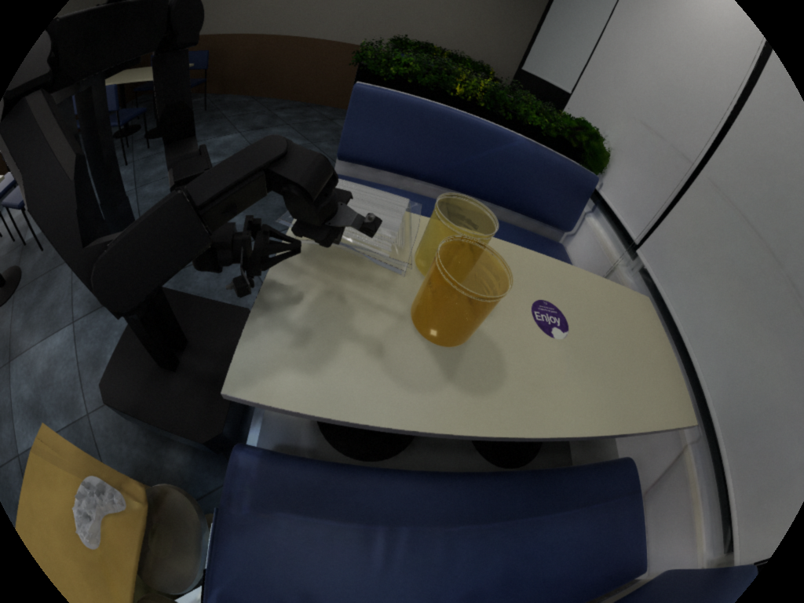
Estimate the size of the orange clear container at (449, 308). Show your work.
Physical span: about 21.2 cm
Edge pixels: (419, 332), (491, 247)
Apparent span = sqrt((491 - 419)^2 + (332 - 247)^2) = 111 px
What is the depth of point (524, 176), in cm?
144.6
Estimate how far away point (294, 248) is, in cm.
51.7
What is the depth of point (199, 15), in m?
0.35
